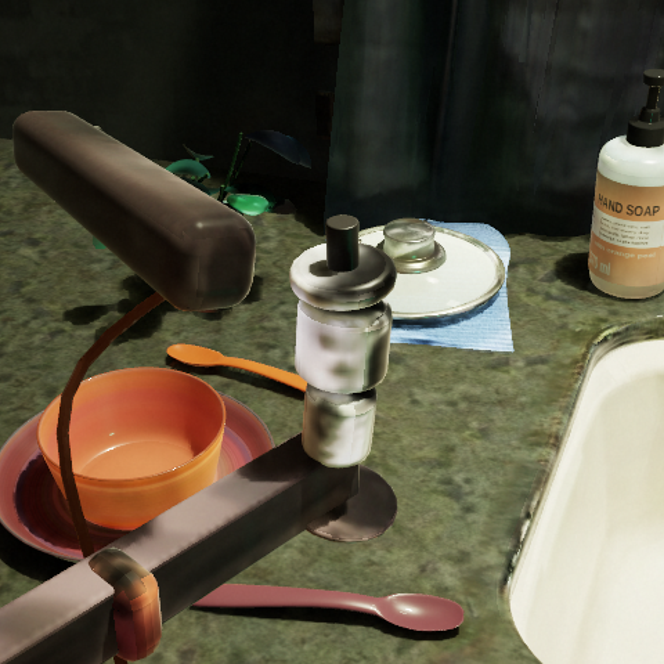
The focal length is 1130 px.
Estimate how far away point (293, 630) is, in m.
0.638
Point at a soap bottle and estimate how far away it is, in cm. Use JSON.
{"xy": [645, 270], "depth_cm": 90.5}
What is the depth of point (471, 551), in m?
0.685
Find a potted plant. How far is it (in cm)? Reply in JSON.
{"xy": [256, 199], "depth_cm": 88.3}
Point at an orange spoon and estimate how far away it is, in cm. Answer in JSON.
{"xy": [202, 353], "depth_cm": 88.0}
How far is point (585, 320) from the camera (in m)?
0.903
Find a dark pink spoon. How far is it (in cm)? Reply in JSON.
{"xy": [443, 610], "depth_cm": 63.8}
